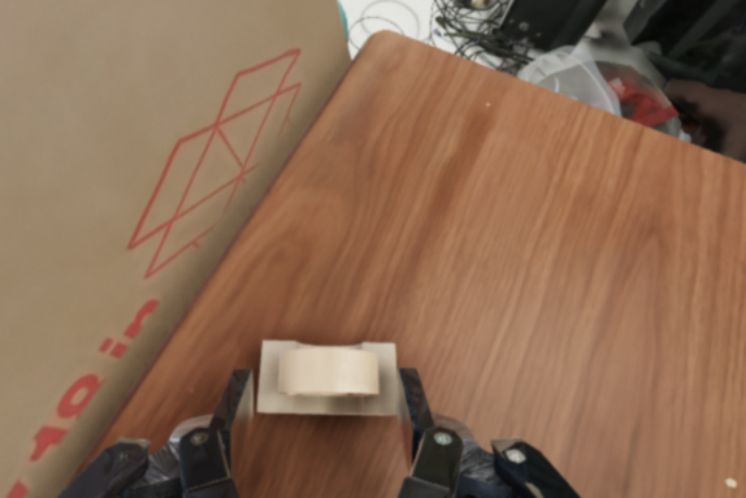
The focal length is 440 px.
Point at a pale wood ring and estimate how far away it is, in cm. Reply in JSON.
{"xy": [324, 380], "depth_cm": 16.0}
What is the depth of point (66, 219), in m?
0.176
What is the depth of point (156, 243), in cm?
22.3
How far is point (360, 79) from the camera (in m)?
0.305
